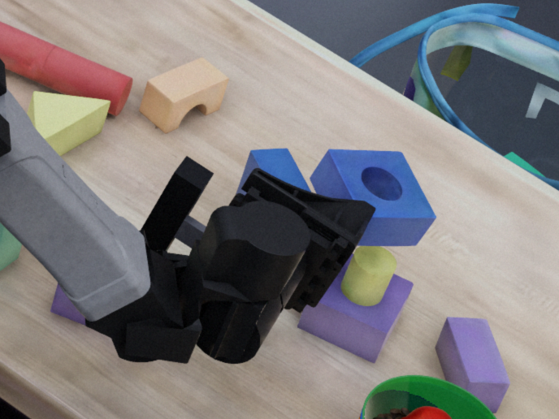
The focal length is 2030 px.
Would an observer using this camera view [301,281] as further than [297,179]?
No

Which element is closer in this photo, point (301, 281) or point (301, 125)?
point (301, 281)

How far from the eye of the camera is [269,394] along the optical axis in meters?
1.688

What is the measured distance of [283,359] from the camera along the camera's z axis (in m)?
1.724

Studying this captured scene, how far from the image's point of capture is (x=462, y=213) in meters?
1.937

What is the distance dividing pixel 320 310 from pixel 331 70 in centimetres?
39.1

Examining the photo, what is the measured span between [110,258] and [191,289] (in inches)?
3.53

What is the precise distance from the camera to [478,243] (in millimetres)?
1910

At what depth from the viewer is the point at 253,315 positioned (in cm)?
148.2

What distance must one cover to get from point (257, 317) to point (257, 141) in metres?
0.477

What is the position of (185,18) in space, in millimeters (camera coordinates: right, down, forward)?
(-95, -194, 2055)

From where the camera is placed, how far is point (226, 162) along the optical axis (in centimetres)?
190.0

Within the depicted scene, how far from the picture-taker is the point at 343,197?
65.31 inches

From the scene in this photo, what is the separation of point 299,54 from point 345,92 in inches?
2.65

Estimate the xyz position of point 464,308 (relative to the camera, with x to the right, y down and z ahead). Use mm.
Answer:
(167, 89, 1835)

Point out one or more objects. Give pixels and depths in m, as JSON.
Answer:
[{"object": "light orange arch block", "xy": [166, 113], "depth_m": 1.895}, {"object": "blue block", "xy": [413, 210], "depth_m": 1.672}, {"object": "yellow cylinder", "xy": [361, 289], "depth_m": 1.733}]

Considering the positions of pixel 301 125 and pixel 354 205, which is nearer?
pixel 354 205

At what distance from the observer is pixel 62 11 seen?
200.9 cm
